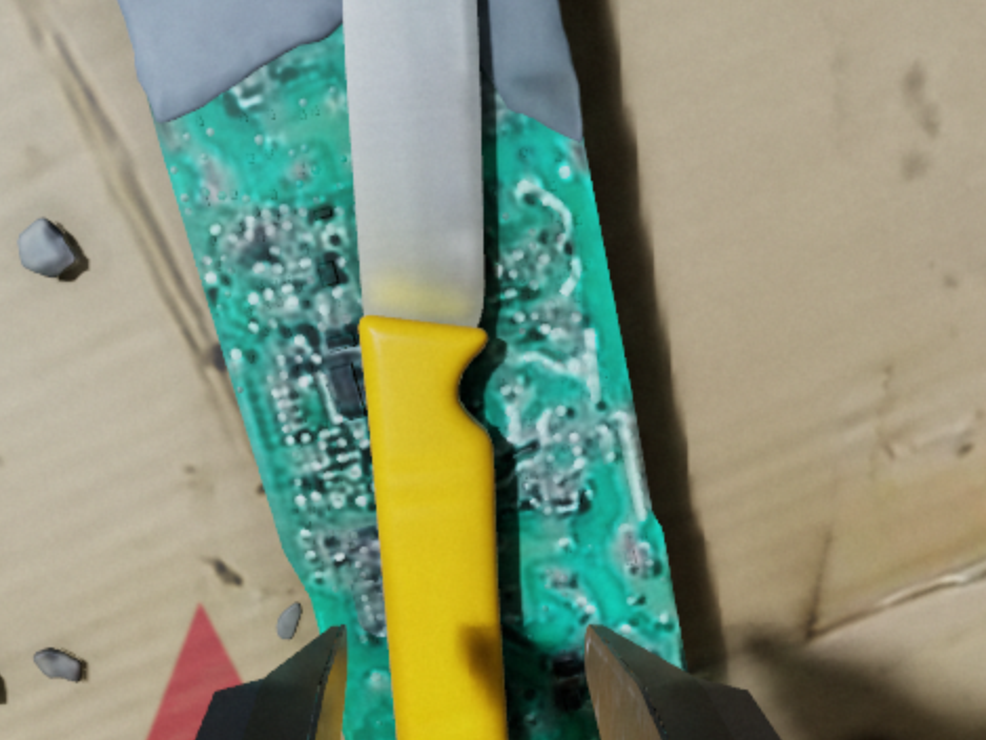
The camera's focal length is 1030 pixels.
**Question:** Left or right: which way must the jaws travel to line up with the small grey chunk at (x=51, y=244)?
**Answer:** left

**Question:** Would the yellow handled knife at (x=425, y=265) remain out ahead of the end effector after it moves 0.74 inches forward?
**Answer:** yes

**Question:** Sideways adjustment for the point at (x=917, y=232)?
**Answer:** right 9.4 centimetres

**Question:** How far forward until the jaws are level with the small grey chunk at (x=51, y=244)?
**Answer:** 7.1 centimetres

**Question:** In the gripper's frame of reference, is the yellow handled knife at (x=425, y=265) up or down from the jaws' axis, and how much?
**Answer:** up 5.1 centimetres

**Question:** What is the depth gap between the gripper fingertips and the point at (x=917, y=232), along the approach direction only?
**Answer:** 7.7 centimetres

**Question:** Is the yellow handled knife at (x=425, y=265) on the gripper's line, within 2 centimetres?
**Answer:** no

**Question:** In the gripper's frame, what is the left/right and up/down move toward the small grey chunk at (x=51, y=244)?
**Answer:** left 7.9 centimetres, up 5.3 centimetres

